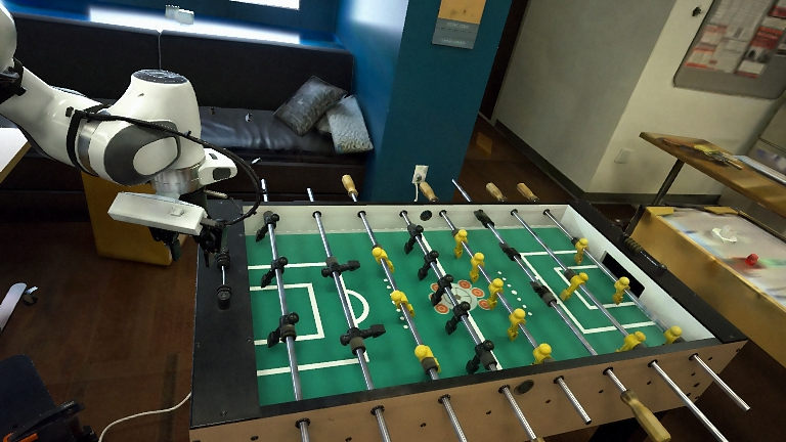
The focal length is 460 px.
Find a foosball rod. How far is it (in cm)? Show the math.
Pixel: (578, 280)
Edges: (560, 298), (585, 274)
Span in pixels = √((585 - 560)² + (298 - 274)²) = 35 px
Actual span ≈ 10.8 cm
Distance from the camera = focal length · actual span / span in pixels = 460 · 10.8 / 35 = 141.9 cm
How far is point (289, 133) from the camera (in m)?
2.747
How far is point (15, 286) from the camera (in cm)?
188.7
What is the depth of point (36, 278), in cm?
209.0
